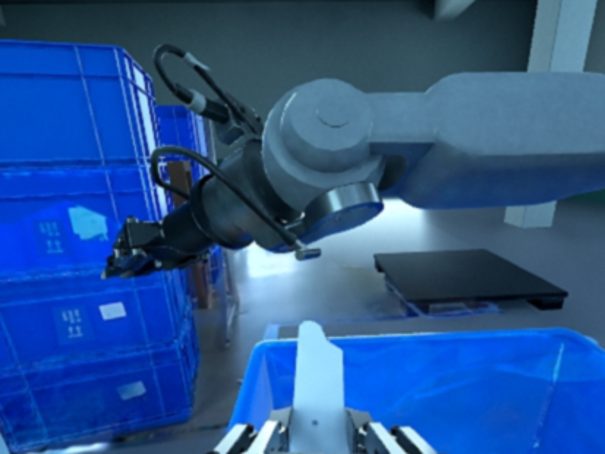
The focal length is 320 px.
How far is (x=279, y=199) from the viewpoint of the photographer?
0.909 feet

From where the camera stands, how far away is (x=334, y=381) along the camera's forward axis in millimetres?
207

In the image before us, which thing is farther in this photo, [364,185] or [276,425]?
[364,185]

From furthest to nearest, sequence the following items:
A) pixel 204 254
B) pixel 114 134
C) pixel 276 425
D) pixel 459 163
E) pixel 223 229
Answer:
pixel 114 134
pixel 204 254
pixel 223 229
pixel 459 163
pixel 276 425

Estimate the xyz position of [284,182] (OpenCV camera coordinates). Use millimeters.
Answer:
(-10, -29, 225)

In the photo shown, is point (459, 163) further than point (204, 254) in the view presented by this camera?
No

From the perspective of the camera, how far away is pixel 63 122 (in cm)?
113.7

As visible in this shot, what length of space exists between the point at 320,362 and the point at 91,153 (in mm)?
1236

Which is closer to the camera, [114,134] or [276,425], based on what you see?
[276,425]

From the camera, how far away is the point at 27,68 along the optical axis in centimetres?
109.3

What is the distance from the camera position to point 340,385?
20.5 centimetres

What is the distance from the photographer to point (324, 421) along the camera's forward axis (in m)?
0.190

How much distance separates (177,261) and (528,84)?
13.81 inches

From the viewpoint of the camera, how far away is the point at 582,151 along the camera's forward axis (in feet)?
0.675

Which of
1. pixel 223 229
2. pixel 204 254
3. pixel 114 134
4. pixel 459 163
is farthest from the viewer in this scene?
pixel 114 134

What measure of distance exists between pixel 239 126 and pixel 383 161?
5.14 inches

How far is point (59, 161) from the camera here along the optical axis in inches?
45.45

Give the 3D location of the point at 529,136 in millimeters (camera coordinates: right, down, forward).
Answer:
(150, -58, 206)

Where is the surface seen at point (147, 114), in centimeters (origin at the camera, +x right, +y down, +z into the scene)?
(-62.8, -45.2, 143.6)

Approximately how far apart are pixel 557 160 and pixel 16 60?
1412mm

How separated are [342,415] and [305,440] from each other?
27mm

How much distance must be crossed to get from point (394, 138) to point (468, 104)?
5.4 centimetres

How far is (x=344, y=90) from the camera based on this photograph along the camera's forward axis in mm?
214
